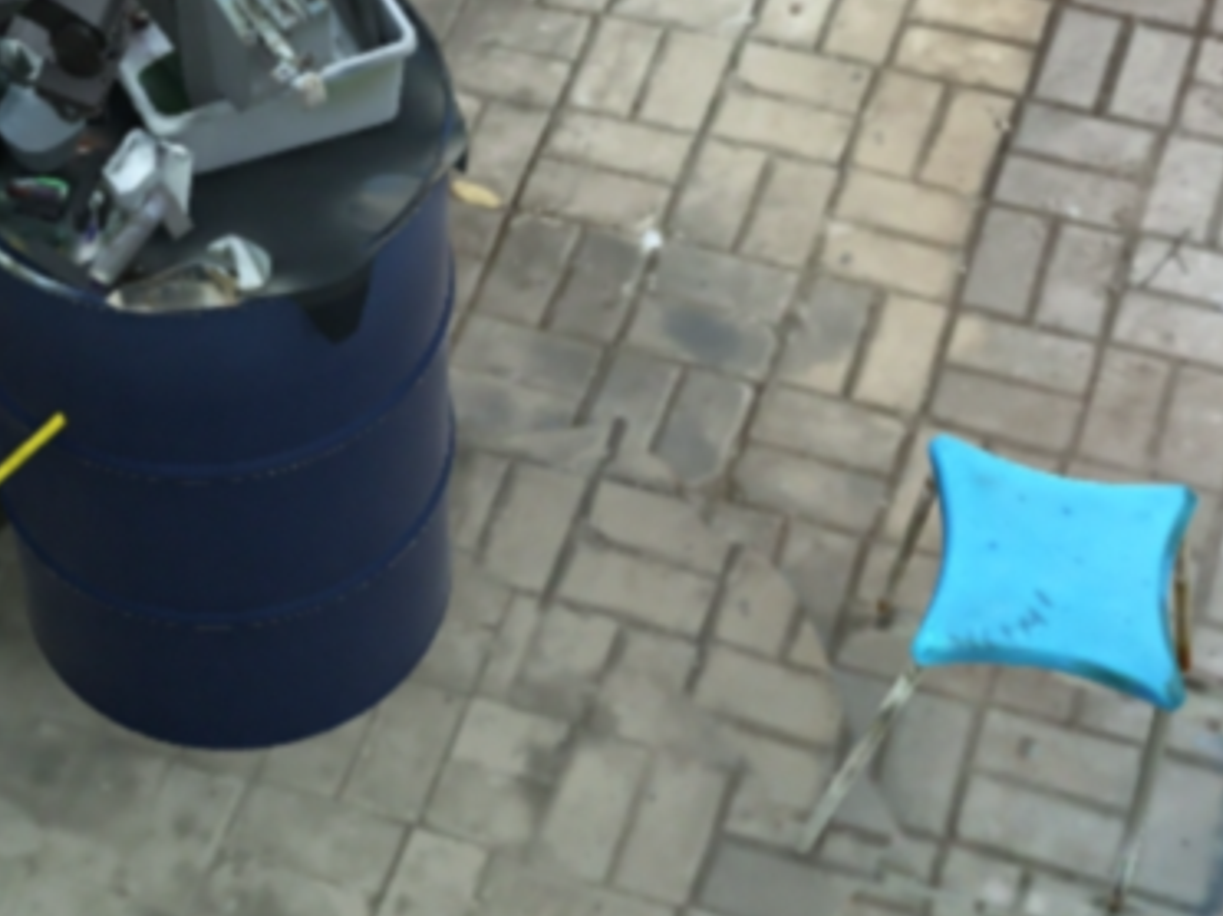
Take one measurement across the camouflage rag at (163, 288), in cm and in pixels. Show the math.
Real span: about 12.2 cm
Endpoints: (115, 292), (237, 283)
Span in pixels = sqrt((237 - 115)^2 + (292 - 283)^2) = 122 px
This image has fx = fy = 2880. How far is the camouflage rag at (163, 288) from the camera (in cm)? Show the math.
Distance = focal length * real span / span in pixels = 2880 * 12.2 / 122 = 288.0 cm
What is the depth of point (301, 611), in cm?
334.5
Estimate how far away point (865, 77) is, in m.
4.189
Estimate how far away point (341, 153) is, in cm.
301.6
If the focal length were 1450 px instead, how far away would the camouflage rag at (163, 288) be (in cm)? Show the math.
Distance = focal length * real span / span in pixels = 1450 * 12.2 / 122 = 145.0 cm
